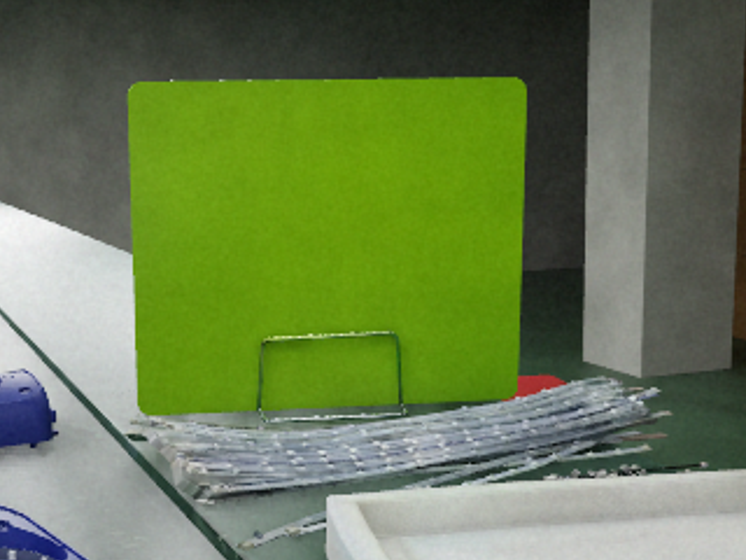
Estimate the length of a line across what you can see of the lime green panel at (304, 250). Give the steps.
Real span: about 39.2 cm
Edge pixels: (133, 252), (522, 248)
Apparent span = sqrt((522 - 133)^2 + (252 - 248)^2) = 389 px
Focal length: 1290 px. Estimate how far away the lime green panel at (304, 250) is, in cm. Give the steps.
Depth = focal length * real span / apparent span = 1290 * 39.2 / 389 = 130.0 cm
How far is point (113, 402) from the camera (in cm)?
138.7
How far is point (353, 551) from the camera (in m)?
0.741
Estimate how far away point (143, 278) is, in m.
1.276
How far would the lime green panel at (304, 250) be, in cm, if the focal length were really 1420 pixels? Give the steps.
Depth = focal length * real span / apparent span = 1420 * 39.2 / 389 = 143.1 cm
